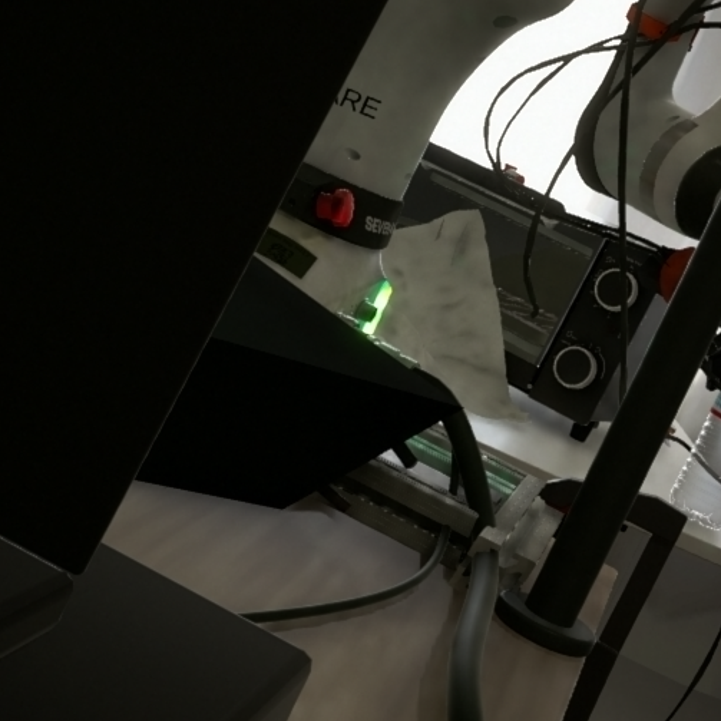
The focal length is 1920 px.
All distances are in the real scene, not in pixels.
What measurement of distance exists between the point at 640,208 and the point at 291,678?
1.093 meters

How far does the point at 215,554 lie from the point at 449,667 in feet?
0.515

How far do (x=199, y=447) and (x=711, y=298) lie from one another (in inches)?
11.97

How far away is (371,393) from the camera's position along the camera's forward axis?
3.694 ft

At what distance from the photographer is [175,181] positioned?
0.555 meters

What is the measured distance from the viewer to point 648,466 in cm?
112.5

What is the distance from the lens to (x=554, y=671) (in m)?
1.097

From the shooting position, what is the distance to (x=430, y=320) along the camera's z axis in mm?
1980

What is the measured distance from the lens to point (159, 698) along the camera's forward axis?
1.757ft

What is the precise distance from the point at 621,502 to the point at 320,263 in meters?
0.284

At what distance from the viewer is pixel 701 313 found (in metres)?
1.102

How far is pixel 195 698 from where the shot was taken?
548 millimetres

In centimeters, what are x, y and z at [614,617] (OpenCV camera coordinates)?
(17.7, 17.9, 134.4)

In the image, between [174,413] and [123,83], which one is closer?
[123,83]

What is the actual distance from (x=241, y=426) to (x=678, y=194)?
617mm

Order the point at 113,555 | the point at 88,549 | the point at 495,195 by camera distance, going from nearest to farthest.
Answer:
1. the point at 88,549
2. the point at 113,555
3. the point at 495,195

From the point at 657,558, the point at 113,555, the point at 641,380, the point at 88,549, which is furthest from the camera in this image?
the point at 657,558

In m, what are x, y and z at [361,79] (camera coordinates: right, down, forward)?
(0.001, -0.190, 1.298)

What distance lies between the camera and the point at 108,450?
545 mm

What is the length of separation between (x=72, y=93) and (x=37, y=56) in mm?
16

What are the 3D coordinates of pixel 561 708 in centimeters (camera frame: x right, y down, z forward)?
(10.8, 18.7, 103.3)

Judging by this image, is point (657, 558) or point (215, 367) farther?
point (657, 558)

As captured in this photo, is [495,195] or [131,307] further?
[495,195]
